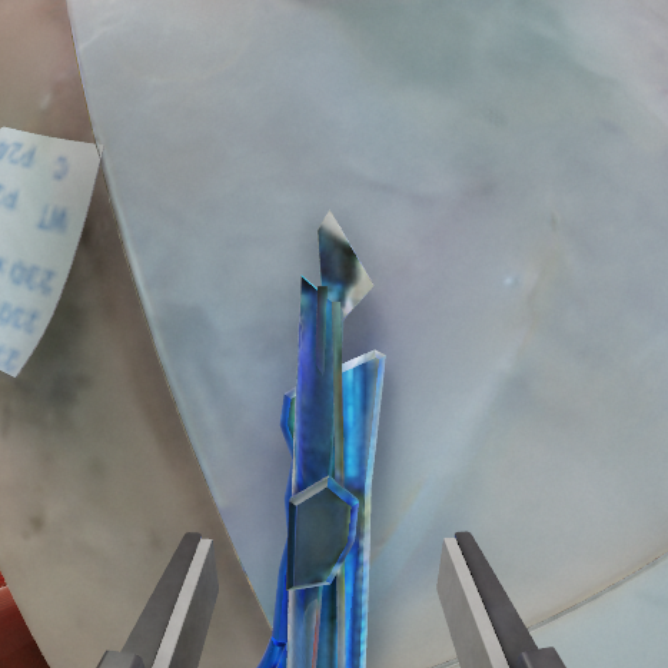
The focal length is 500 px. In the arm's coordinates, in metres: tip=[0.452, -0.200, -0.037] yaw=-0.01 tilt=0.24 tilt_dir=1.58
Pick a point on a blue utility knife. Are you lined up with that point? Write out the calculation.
Blue utility knife: pixel (311, 416)
Where the gripper would land: (327, 543)
Gap right in the image ≈ -0.004 m
Gap up in the image ≈ 0.037 m
Image right, in the arm's axes = (cos(yaw), sin(yaw)) = (cos(-0.01), sin(-0.01)) = (1.000, -0.010)
Image up, in the arm's axes = (-sin(yaw), cos(yaw)) = (0.010, 1.000)
Move = gap right · image right + gap up · image up = -0.004 · (1.000, -0.010) + 0.037 · (0.010, 1.000) = (-0.004, 0.037) m
Goal = tip + move = (0.452, -0.200) + (-0.004, 0.037) = (0.448, -0.163) m
Distance to move = √((-0.004)² + 0.037²) = 0.037 m
Lined up (within 0.02 m)? 0.037 ≥ 0.02, so no
